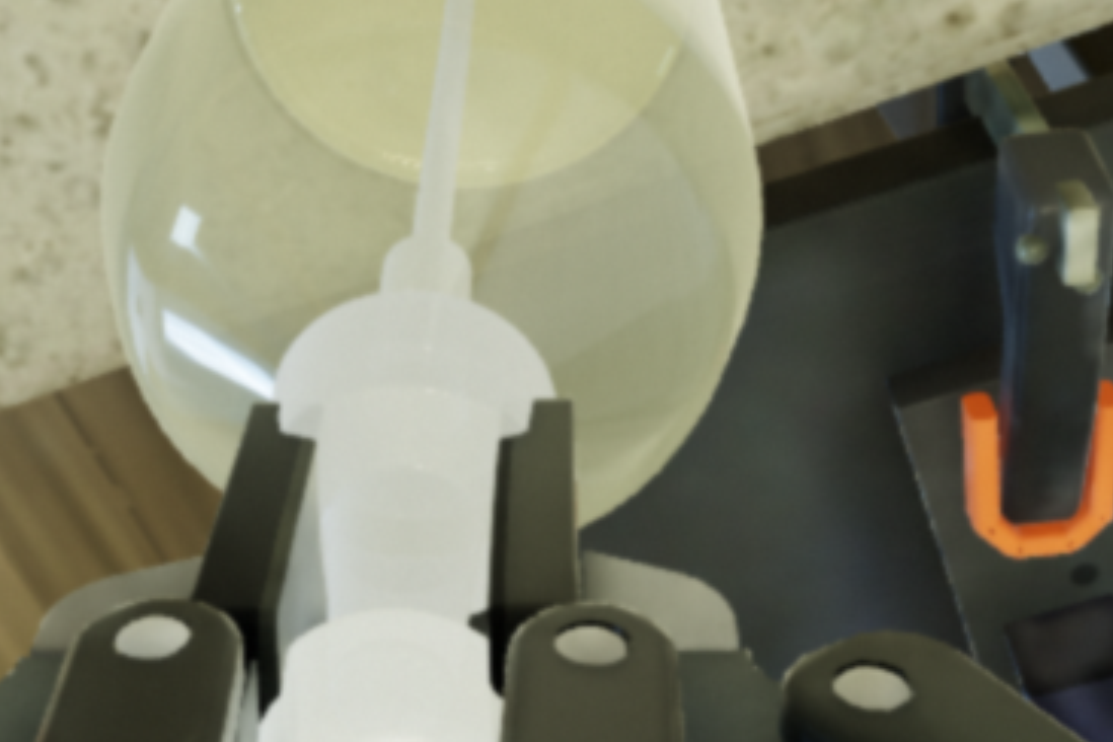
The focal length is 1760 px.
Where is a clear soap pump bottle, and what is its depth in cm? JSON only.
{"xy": [345, 95], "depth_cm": 16.9}
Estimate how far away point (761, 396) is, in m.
0.410
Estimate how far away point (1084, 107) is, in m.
0.383
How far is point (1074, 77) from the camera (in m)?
0.708
